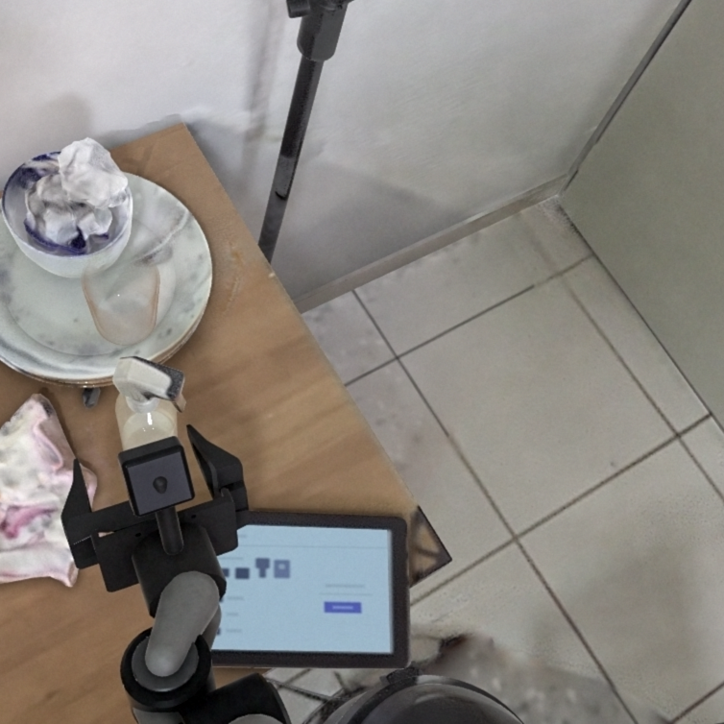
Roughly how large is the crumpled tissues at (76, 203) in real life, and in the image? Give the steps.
Actual size ≈ 10.3 cm
Opposite edges: (39, 246), (114, 162)
Size in the image = √((114 - 39)² + (246 - 162)²) = 113 px
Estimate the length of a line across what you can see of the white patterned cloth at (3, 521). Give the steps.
Actual size ≈ 13.3 cm
Opposite edges: (1, 427), (5, 582)
Size in the image = √((5 - 1)² + (582 - 427)²) = 155 px
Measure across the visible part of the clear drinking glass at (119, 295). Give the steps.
Actual size ≈ 6.6 cm
Opposite edges: (88, 306), (160, 282)
Size in the image = √((160 - 88)² + (306 - 282)²) = 76 px
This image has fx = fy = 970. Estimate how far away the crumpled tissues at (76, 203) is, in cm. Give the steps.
Depth = focal length · actual size / size in the image = 970 · 10.3 / 113 = 88.4 cm
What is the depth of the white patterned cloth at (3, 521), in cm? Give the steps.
Depth = focal length · actual size / size in the image = 970 · 13.3 / 155 = 83.2 cm
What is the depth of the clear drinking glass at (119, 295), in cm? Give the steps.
Depth = focal length · actual size / size in the image = 970 · 6.6 / 76 = 84.2 cm
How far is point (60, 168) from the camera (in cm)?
87.2
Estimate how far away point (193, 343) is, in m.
0.943
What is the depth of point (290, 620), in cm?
84.6
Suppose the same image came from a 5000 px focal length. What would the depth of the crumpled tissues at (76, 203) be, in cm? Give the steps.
Depth = focal length · actual size / size in the image = 5000 · 10.3 / 113 = 455.8 cm
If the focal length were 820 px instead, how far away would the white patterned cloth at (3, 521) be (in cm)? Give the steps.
Depth = focal length · actual size / size in the image = 820 · 13.3 / 155 = 70.4 cm
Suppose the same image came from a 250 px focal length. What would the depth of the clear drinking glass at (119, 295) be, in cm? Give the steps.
Depth = focal length · actual size / size in the image = 250 · 6.6 / 76 = 21.7 cm
